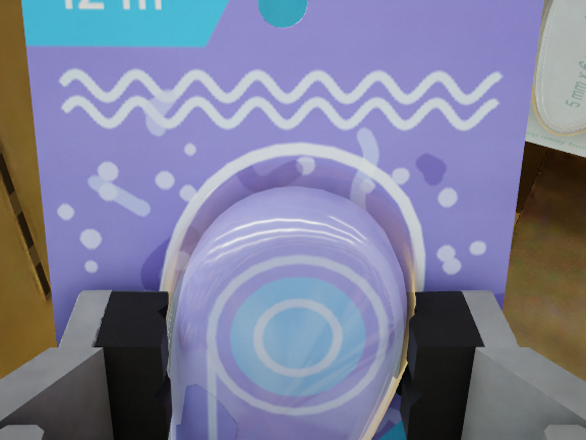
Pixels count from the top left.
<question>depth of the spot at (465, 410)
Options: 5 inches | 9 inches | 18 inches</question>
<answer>5 inches</answer>
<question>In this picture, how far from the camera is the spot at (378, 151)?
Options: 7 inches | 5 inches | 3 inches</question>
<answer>5 inches</answer>
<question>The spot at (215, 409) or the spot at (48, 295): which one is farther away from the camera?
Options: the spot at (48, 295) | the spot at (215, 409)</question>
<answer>the spot at (48, 295)</answer>
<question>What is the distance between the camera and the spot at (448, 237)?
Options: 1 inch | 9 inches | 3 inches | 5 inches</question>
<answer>5 inches</answer>
